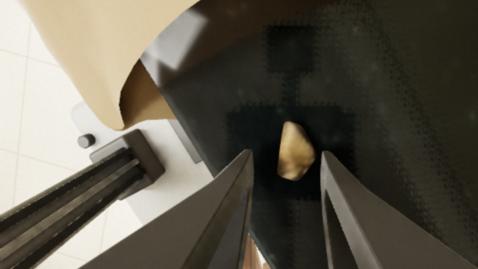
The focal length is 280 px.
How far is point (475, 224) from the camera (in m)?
0.125
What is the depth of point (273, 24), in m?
0.115
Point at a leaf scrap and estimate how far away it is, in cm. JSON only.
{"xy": [297, 153], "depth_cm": 11.8}
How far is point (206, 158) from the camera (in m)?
0.128
